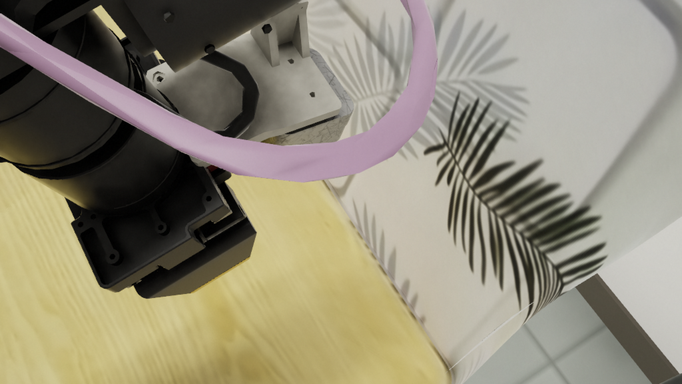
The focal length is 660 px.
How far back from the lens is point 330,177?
4.0 in
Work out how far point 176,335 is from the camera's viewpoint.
23.4 in
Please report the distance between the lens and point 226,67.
9.5 in
